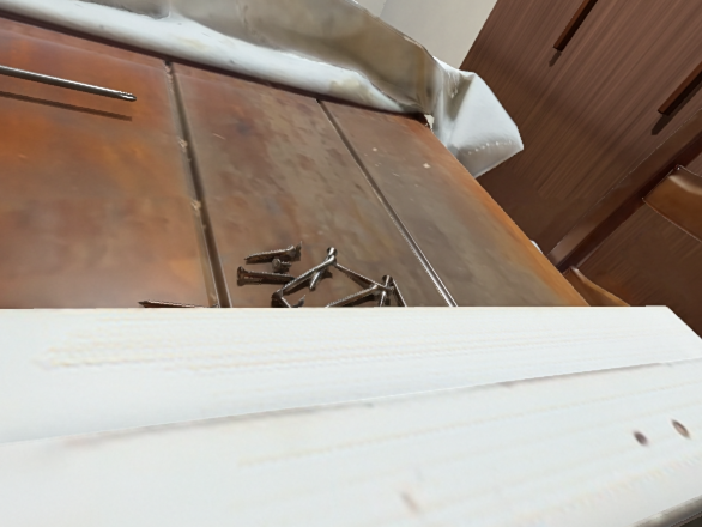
please estimate depth for the surface at (380,494)
A. 5.3 cm
B. 11.1 cm
C. 3.7 cm
D. 7.6 cm
B. 11.1 cm

which one closer to camera, the chair at (695,204) or the surface at (635,216)?
A. the surface at (635,216)
B. the chair at (695,204)
B. the chair at (695,204)

What's the range from the camera to the surface at (552,338)?
A. 12.7 cm
B. 22.8 cm
C. 41.0 cm
B. 22.8 cm

